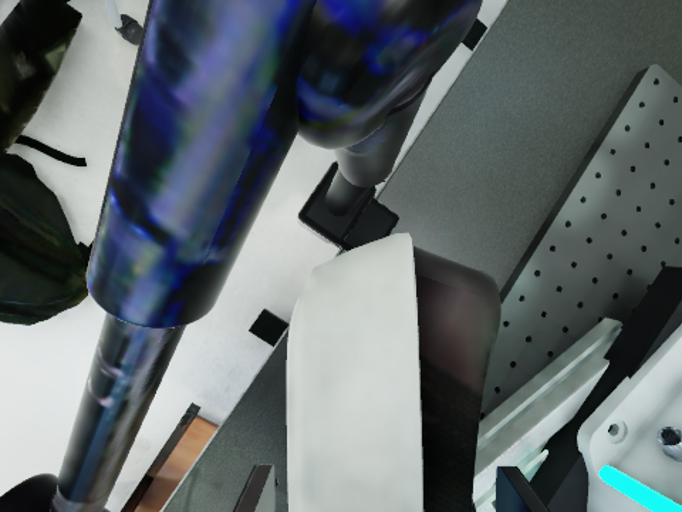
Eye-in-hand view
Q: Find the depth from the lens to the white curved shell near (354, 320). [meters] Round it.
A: 0.14 m
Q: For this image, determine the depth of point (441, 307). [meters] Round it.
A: 0.14 m
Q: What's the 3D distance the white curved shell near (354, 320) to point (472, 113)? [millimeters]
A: 234 mm
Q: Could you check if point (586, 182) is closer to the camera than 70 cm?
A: yep
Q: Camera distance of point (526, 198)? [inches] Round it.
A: 12 in
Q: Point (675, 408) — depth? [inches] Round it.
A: 9 in
